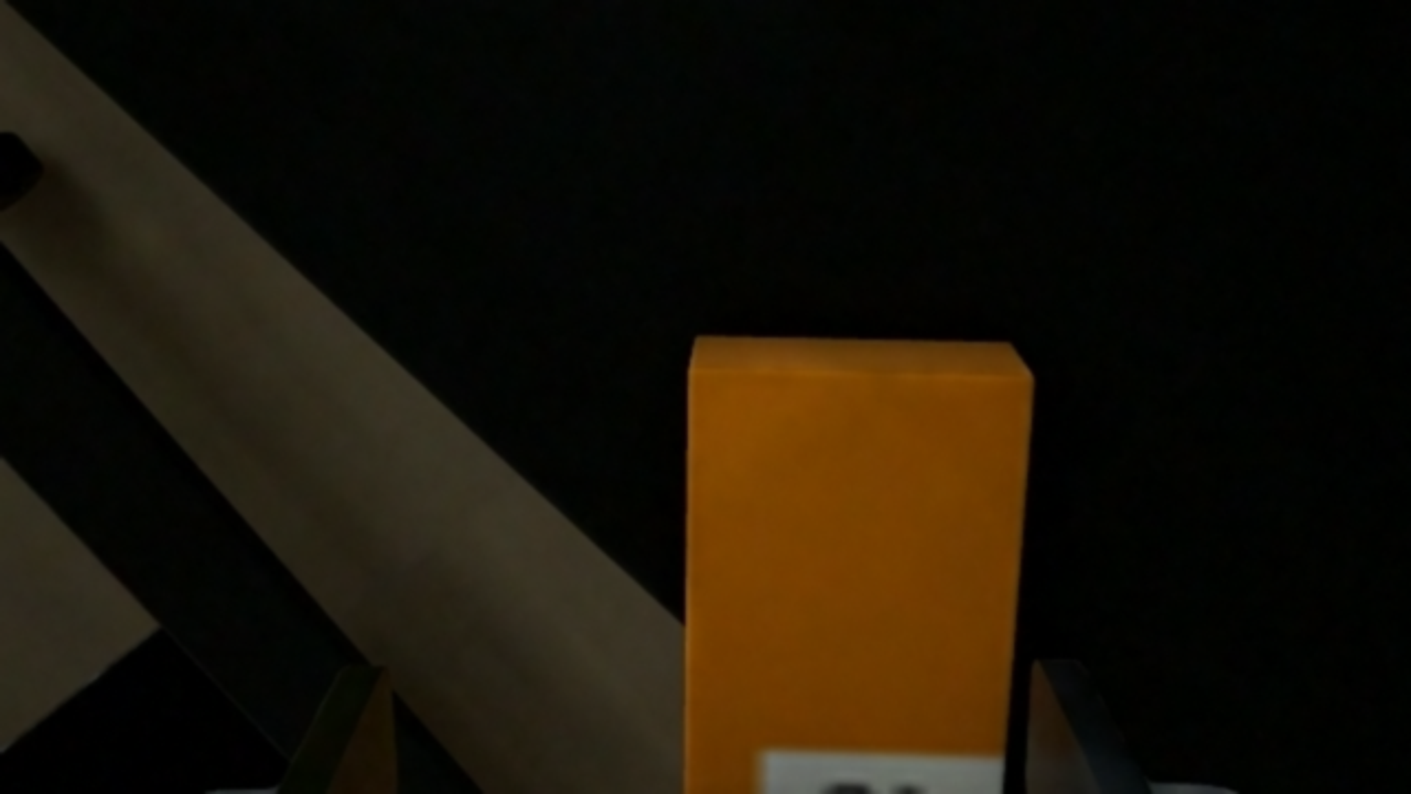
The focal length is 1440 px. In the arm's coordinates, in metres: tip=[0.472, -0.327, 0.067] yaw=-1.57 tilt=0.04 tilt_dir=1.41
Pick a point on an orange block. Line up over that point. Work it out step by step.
Orange block: pixel (900, 510)
Spot straight below the gripper: (715, 619)
Error right in the image ≈ 0.029 m
Error up in the image ≈ 0.019 m
Image right, in the arm's axes = (cos(yaw), sin(yaw)) = (cos(-1.57), sin(-1.57)) = (0.001, -1.000)
Image up, in the arm's axes = (-sin(yaw), cos(yaw)) = (1.000, 0.001)
Move = error right × image right + error up × image up = 0.029 × (0.001, -1.000) + 0.019 × (1.000, 0.001) = (0.019, -0.029) m
Target = tip + move = (0.472, -0.327) + (0.019, -0.029) = (0.491, -0.356) m
Length of the move = √(0.019² + (-0.029)²) = 0.035 m
Lined up already (within 0.02 m)? 0.035 ≥ 0.02, so no
